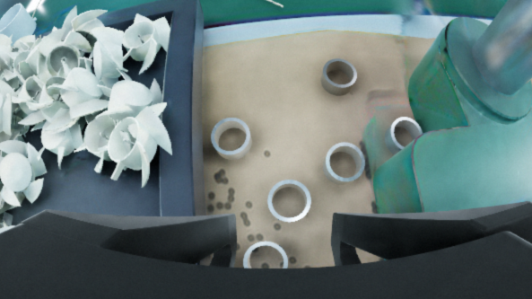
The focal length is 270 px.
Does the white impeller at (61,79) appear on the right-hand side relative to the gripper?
No
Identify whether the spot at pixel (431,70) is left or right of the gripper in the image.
The spot at pixel (431,70)? right.
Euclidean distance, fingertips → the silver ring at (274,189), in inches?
approx 1.8 in
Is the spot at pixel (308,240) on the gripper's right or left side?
Right for the spot at pixel (308,240).
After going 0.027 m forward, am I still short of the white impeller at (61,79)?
Yes
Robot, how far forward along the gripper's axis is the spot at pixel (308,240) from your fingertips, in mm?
Approx. 41 mm.
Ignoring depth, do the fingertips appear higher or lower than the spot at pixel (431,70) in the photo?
The fingertips are lower in the photo.
